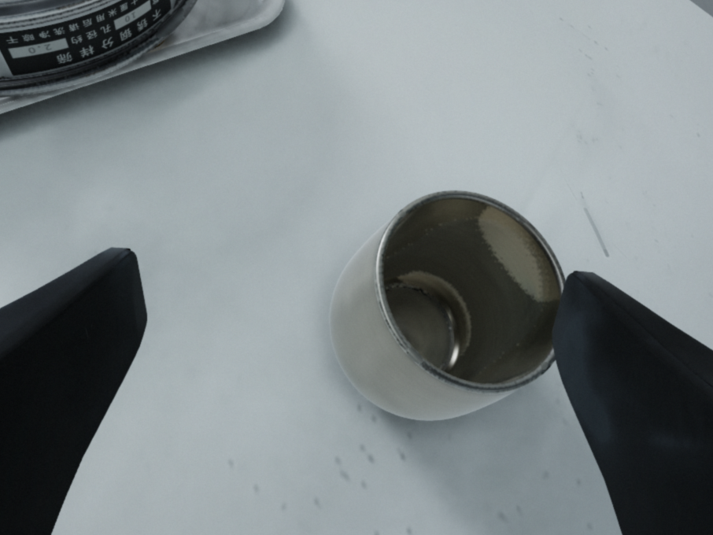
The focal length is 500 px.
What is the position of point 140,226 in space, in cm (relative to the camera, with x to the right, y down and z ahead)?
(-9.3, -1.8, 21.7)

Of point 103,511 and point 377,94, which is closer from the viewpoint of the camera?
point 103,511

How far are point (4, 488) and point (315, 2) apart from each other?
0.286m

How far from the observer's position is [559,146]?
0.297 m

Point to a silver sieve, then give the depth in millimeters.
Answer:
(81, 21), 198 millimeters

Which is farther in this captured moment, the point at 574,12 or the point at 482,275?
the point at 574,12

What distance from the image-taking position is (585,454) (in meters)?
0.232

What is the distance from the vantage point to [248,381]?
20.6 centimetres

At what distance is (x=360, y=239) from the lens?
241 mm

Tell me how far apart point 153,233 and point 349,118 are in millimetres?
117

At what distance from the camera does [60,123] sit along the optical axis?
224 mm

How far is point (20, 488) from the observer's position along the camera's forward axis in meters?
0.082

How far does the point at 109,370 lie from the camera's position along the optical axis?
108 millimetres

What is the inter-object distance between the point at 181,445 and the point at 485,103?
242 millimetres

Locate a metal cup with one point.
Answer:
(479, 289)

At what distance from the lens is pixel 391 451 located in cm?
21.0

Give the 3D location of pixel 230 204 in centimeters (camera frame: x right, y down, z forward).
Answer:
(-5.8, -3.0, 23.1)

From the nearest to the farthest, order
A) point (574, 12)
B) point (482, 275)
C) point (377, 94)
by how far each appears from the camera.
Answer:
point (482, 275), point (377, 94), point (574, 12)

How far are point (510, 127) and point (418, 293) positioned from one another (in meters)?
0.130
